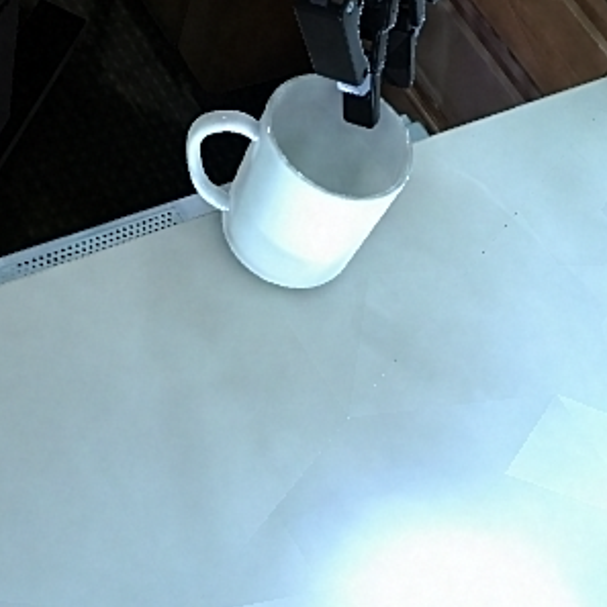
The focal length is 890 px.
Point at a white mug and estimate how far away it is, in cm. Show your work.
Pixel: (305, 146)
Edge pixels: (222, 222), (400, 119)
Size in pixels = sqrt((400 - 222)**2 + (222 - 119)**2) = 206 px
Real size ~ 12.7 cm
Depth = focal length * real size / size in pixels = 890 * 12.7 / 206 = 54.9 cm
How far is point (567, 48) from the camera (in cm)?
109.8
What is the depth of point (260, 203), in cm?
52.2
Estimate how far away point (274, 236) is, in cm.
53.2
